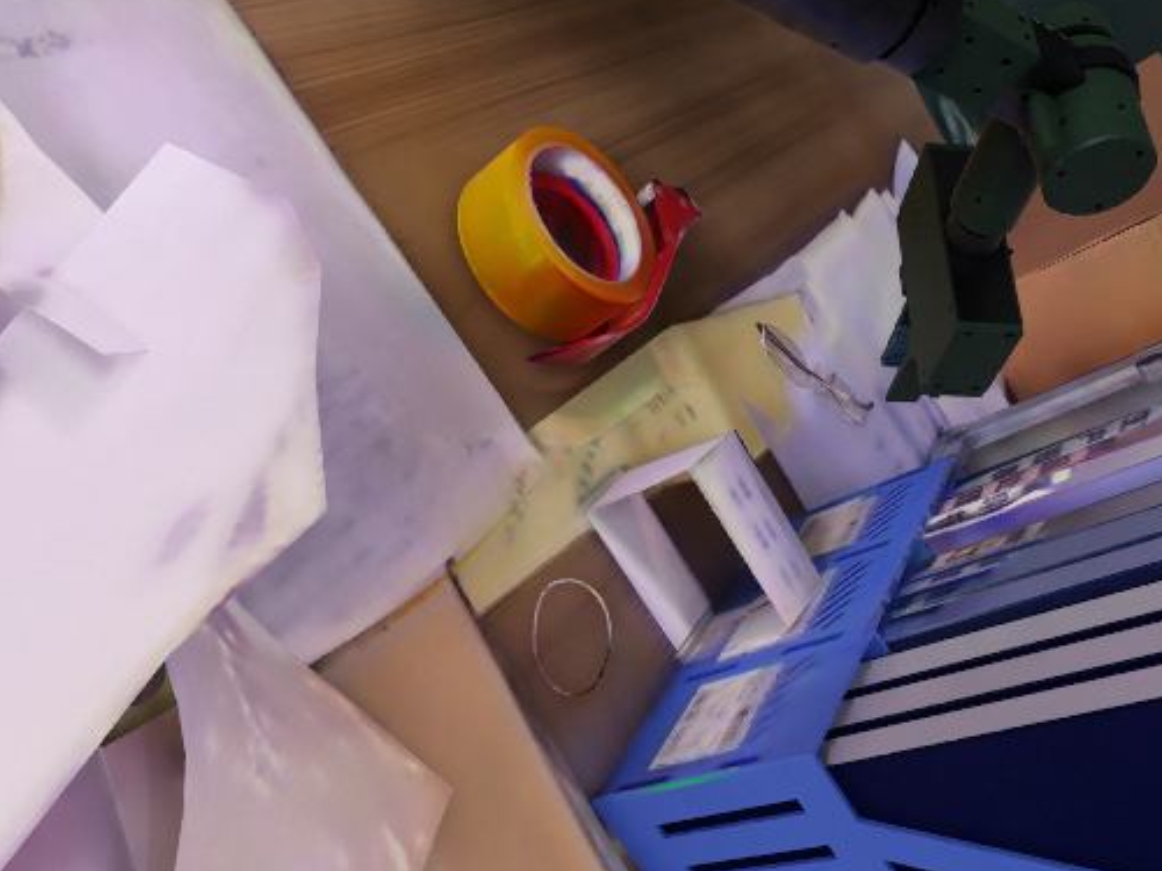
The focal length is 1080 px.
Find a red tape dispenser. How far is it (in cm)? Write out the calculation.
Position in the image: (531, 221)
Endpoints: (462, 195), (655, 303)
Size in pixels = √((655 − 462)² + (303 − 195)²) = 221 px
True size ≈ 12.6 cm
Depth = focal length × true size ÷ size in pixels = 1080 × 12.6 ÷ 221 = 61.6 cm
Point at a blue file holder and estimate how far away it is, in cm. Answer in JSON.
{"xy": [772, 681], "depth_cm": 54.7}
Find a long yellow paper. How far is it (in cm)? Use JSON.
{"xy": [719, 356], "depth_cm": 77.2}
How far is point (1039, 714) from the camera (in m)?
0.419
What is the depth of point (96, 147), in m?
0.466
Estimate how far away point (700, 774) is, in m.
0.509
